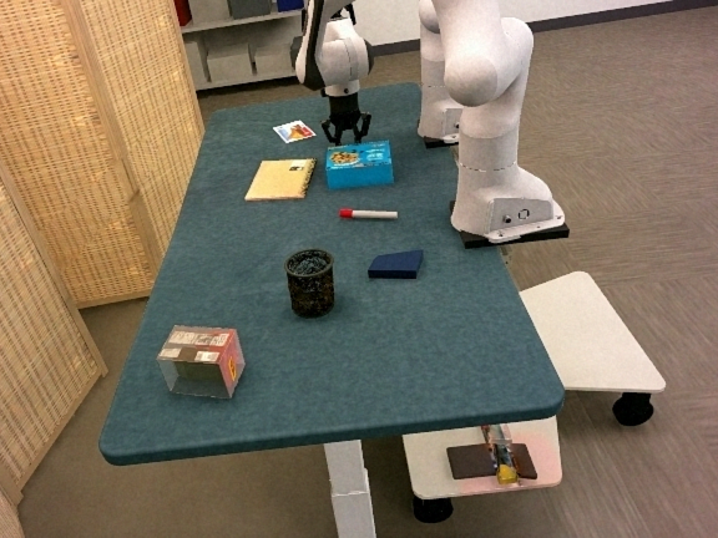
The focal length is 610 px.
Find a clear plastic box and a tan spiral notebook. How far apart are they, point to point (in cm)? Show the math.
Clear plastic box: pixel (208, 372), depth ~ 95.2 cm
Tan spiral notebook: pixel (296, 184), depth ~ 155.5 cm
Difference in the image plane ~ 40.0 cm
Depth difference = 155.5 - 95.2 = 60.3 cm
Total distance = sqrt(difference in the image plane**2 + depth difference**2) = sqrt(40.0**2 + 60.3**2) = 72.4 cm
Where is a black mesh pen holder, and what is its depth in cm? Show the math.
Pixel: (304, 309)
Edge pixels: (308, 248), (310, 318)
Size in pixels = sqrt((310 - 308)**2 + (318 - 248)**2) = 70 px
Physical size ~ 13.1 cm
Distance = focal length * physical size / size in pixels = 610 * 13.1 / 70 = 114.2 cm
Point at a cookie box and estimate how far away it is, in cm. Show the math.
Pixel: (350, 157)
Edge pixels: (326, 168), (391, 161)
Size in pixels = sqrt((391 - 326)**2 + (168 - 161)**2) = 65 px
Physical size ~ 15.8 cm
Distance = focal length * physical size / size in pixels = 610 * 15.8 / 65 = 148.3 cm
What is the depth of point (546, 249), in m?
2.443
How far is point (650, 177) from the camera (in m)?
2.787
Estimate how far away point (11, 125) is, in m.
2.074
